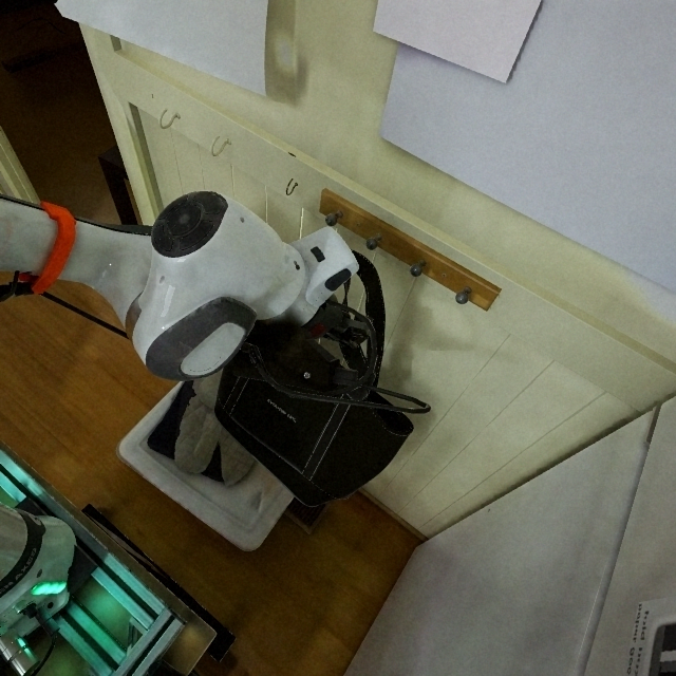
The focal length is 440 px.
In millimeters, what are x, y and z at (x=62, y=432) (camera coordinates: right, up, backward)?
(-992, -341, -1591)

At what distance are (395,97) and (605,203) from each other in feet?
0.908

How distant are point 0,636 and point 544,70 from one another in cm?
95.6

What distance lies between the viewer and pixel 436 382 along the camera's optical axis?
2.985ft

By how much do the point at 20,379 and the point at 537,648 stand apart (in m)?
1.873

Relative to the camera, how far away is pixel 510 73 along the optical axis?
0.460 metres

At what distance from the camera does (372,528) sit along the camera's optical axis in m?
1.542

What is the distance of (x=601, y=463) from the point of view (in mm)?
604

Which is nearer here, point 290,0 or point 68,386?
point 290,0

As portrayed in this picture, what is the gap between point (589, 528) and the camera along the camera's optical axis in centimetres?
52.4

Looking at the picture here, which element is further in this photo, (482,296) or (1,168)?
(1,168)

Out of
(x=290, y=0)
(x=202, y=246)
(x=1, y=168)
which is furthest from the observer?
(x=1, y=168)

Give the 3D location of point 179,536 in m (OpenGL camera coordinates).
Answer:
(-0.524, -0.653, -1.454)

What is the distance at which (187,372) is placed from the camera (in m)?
0.414

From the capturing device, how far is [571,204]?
0.511 meters

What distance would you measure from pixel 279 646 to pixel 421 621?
2.113 feet

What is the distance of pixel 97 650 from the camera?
2.164 ft
